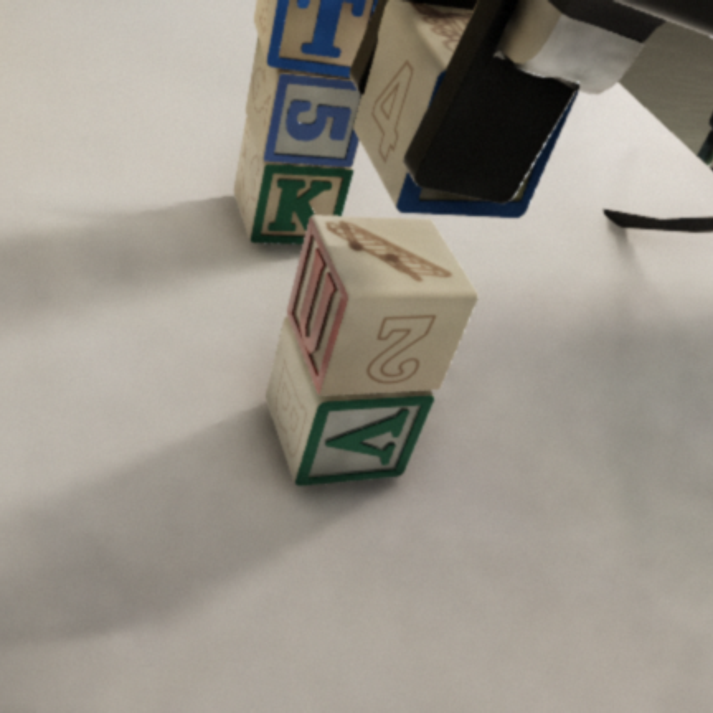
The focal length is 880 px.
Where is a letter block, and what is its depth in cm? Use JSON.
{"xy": [375, 292], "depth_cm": 18.1}
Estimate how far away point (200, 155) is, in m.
0.324
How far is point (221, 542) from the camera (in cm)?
20.0
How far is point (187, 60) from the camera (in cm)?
38.1
